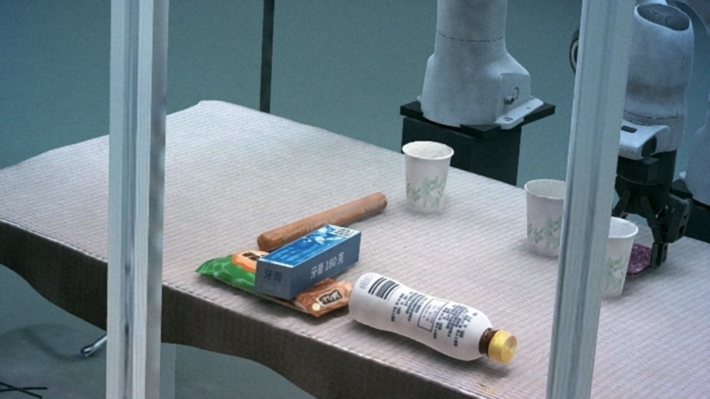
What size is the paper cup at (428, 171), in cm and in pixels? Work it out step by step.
Actual size ~ 10.6 cm
Opposite edges: (428, 141), (428, 214)
Apparent size = 214 - 141 = 73 px
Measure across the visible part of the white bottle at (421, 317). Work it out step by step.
Actual size ~ 5.5 cm
Opposite edges: (414, 339), (430, 295)
Apparent size = sqrt((430 - 414)**2 + (339 - 295)**2) = 47 px
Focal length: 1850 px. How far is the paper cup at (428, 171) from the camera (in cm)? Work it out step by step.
Depth = focal length * actual size / apparent size = 1850 * 10.6 / 73 = 268.6 cm
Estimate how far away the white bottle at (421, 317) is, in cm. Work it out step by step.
Depth = focal length * actual size / apparent size = 1850 * 5.5 / 47 = 216.5 cm
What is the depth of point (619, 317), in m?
2.314
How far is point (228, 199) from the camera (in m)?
2.620
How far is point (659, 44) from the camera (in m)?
2.324
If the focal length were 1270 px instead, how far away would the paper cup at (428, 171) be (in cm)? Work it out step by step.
Depth = focal length * actual size / apparent size = 1270 * 10.6 / 73 = 184.4 cm
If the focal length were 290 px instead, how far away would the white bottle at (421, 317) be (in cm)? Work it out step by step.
Depth = focal length * actual size / apparent size = 290 * 5.5 / 47 = 33.9 cm
